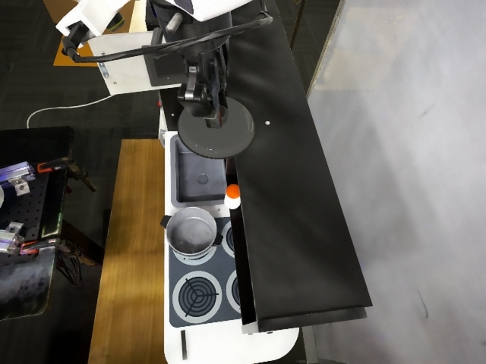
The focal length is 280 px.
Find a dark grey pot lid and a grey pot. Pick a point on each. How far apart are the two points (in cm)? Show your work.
Dark grey pot lid: at (206, 141), depth ~ 39.8 cm
Grey pot: at (196, 222), depth ~ 76.2 cm
Gap in the image plane ~ 18.4 cm
Depth gap = 76.2 - 39.8 = 36.4 cm
Straight-line distance = sqrt(gap in the image plane**2 + depth gap**2) = sqrt(18.4**2 + 36.4**2) = 40.8 cm
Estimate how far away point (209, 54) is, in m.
0.316
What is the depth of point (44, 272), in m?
0.742
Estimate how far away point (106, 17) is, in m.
0.253
